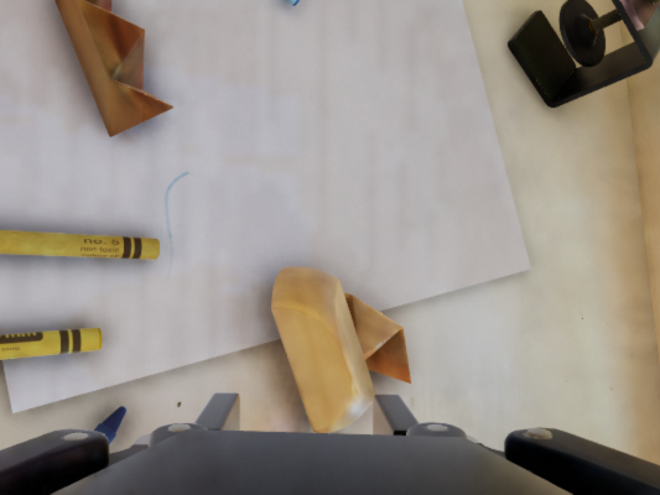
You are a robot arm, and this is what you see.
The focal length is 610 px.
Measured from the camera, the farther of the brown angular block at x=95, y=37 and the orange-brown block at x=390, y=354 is the orange-brown block.
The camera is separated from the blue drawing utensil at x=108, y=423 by 210 millimeters.
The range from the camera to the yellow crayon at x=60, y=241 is 208 millimeters.
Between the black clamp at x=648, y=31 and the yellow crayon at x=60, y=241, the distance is 331 millimeters.
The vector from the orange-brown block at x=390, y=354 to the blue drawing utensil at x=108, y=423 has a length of 124 millimeters.
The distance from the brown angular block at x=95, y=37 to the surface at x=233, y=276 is 105 millimeters.
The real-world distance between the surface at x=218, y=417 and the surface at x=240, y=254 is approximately 125 millimeters.
